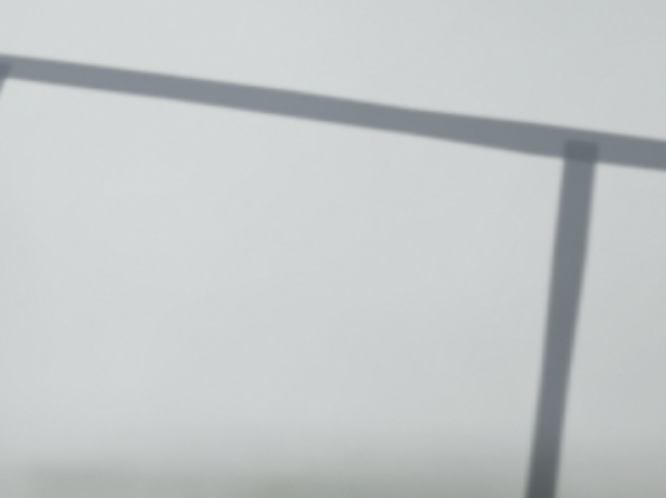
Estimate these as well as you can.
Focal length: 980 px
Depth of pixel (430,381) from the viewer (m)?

0.099

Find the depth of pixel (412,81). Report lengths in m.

0.115

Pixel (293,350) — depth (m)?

0.101

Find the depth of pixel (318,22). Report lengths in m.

0.119

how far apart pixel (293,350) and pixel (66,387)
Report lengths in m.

0.023

